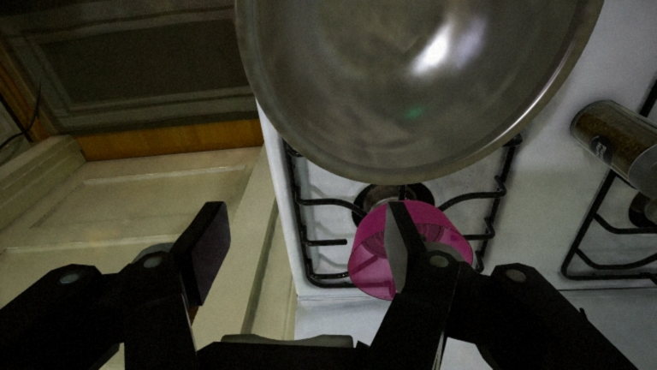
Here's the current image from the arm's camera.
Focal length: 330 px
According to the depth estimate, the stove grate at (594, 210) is 0.366 m from the camera.
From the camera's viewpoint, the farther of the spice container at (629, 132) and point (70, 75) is point (70, 75).
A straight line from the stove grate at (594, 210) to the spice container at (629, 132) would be 0.150 m long.
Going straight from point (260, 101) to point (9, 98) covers 1.651 m.
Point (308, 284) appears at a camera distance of 0.453 m.
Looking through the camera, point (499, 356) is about 0.090 m away.
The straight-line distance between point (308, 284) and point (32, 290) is 0.390 m.
